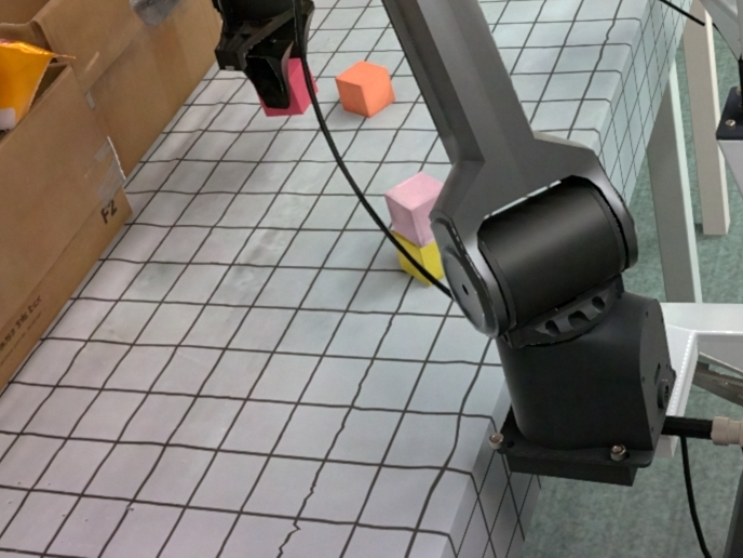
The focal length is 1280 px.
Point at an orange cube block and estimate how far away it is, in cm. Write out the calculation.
Location: (361, 93)
Opposite edges: (357, 61), (373, 116)
Apparent size = sqrt((373 - 357)**2 + (116 - 61)**2) = 57 px
Physical size ~ 5.5 cm
Distance = focal length * physical size / apparent size = 1280 * 5.5 / 57 = 123.5 cm
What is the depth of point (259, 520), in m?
0.79
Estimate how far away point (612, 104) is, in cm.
112.1
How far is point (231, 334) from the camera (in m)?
0.95
